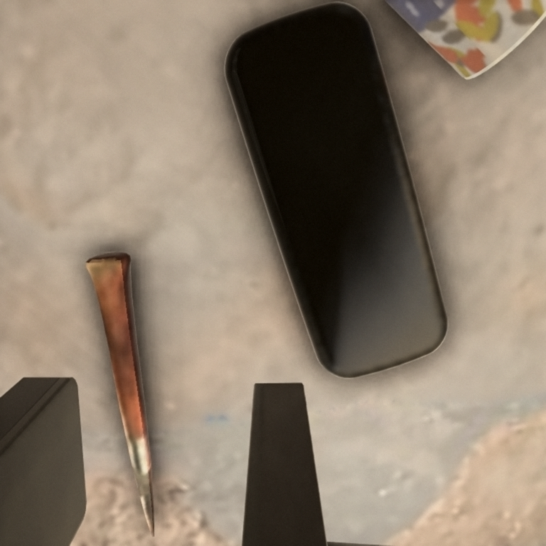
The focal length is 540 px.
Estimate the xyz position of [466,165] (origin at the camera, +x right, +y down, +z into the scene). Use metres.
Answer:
(0.064, -0.035, 0.177)

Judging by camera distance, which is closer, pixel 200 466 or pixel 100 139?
pixel 100 139

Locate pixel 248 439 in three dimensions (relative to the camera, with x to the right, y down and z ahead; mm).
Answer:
(-9, 61, 195)

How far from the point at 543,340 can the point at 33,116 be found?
7.38 inches

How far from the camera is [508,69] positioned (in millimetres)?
171

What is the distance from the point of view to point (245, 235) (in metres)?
0.179

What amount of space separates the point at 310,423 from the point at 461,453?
58 millimetres

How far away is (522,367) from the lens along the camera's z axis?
0.192 metres

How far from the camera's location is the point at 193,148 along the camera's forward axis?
172mm

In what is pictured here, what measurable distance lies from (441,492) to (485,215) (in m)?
0.104

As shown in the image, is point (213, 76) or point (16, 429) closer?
point (16, 429)

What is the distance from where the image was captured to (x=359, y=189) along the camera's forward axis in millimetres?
162

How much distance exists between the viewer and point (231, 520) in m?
0.202

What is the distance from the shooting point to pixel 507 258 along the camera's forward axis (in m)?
0.184

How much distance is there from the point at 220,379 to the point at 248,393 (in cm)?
1.1

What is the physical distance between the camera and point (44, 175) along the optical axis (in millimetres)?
173

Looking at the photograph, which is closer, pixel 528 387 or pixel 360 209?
pixel 360 209
